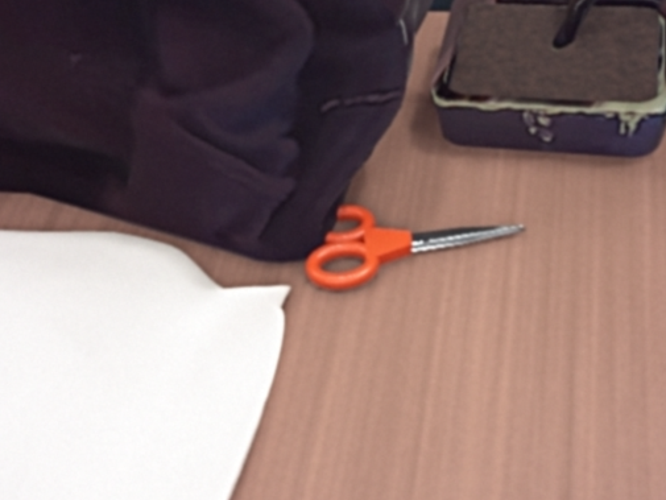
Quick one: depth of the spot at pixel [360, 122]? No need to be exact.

approx. 46 cm

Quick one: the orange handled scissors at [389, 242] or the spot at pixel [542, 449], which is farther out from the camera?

the orange handled scissors at [389, 242]

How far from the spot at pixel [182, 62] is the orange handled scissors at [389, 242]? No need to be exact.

approx. 15 cm

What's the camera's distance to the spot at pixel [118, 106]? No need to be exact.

approx. 48 cm

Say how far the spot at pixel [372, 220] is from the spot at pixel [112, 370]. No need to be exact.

approx. 17 cm

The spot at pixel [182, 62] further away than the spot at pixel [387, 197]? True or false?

false

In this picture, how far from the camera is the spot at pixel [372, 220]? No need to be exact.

approx. 50 cm

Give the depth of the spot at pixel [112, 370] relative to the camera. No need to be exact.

approx. 46 cm

